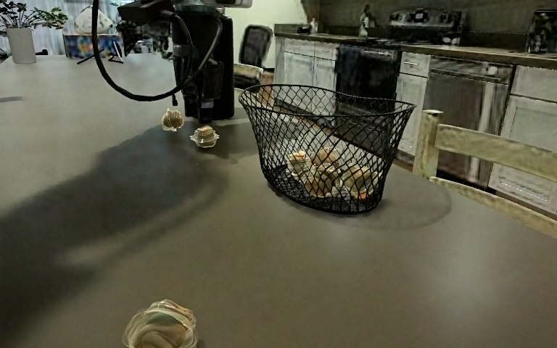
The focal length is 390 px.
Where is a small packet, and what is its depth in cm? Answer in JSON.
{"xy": [202, 138], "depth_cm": 58.9}
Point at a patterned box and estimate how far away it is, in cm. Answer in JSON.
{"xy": [72, 42], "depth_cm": 172.5}
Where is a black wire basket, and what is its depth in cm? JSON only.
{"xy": [380, 190], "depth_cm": 43.3}
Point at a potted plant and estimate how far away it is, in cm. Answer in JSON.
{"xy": [49, 17], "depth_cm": 156.6}
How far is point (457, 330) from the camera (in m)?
0.262
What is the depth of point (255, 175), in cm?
51.0
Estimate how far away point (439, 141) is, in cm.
70.6
